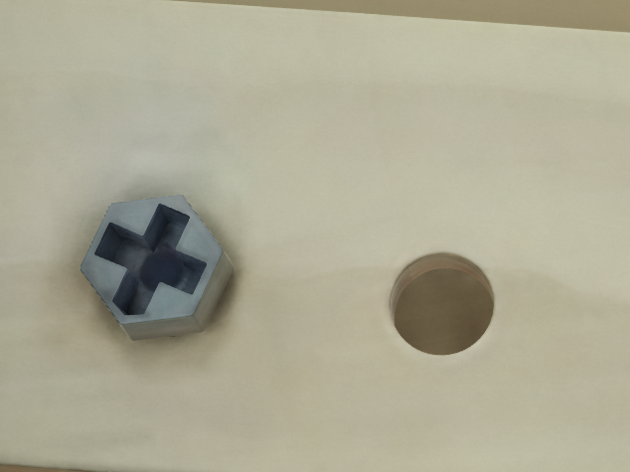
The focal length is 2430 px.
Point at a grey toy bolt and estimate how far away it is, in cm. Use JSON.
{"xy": [140, 251], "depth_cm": 34.4}
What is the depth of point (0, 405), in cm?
34.1
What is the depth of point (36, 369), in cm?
34.2
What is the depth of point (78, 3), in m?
0.357
